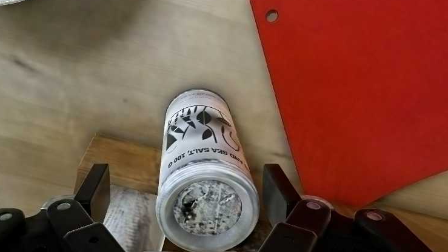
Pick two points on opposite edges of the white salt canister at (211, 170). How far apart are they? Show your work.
Physical size: about 4.5 cm
Endpoints: (160, 170), (249, 170)
Apparent size = 249 - 160 = 89 px
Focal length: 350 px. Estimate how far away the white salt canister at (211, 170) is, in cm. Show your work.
Depth = focal length * physical size / apparent size = 350 * 4.5 / 89 = 17.7 cm
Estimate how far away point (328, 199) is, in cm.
26.9
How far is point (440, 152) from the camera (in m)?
0.271
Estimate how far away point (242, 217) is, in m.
0.167
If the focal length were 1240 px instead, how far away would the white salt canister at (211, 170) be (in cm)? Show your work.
Depth = focal length * physical size / apparent size = 1240 * 4.5 / 89 = 62.7 cm
